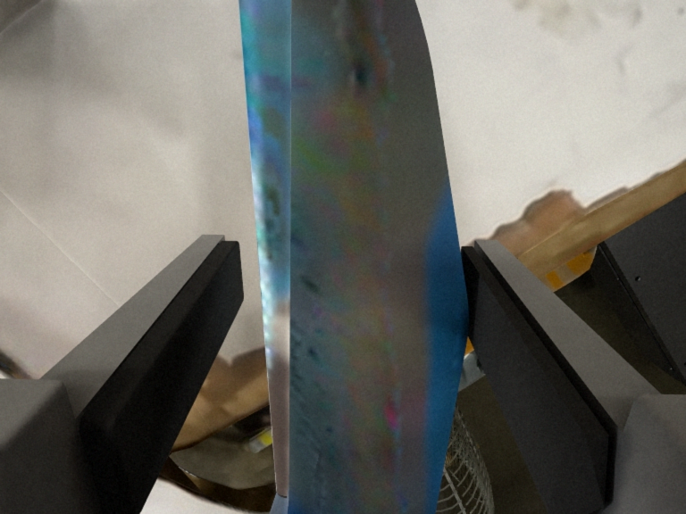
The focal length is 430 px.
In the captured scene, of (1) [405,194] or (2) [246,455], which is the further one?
(2) [246,455]

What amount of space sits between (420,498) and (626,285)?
79.8 cm

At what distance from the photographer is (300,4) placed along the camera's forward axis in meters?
0.058

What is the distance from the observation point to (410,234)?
0.062m

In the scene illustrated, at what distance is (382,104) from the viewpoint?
0.058 m

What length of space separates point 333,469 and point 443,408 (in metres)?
0.021

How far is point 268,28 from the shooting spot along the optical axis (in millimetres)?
63

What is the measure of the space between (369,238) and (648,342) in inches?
37.51

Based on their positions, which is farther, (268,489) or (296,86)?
(268,489)

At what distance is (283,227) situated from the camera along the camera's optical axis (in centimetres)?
6.9

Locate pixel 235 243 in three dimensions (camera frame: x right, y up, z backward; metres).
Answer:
(-0.019, 0.002, -0.076)

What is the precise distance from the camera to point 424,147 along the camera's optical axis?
60mm

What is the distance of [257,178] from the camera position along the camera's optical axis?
6.8 cm

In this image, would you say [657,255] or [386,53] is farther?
[657,255]

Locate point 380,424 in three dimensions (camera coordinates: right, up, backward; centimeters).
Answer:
(0.6, -2.7, -6.8)

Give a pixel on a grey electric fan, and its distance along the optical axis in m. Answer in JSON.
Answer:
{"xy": [458, 443], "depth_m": 0.623}

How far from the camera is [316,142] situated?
6.1 centimetres
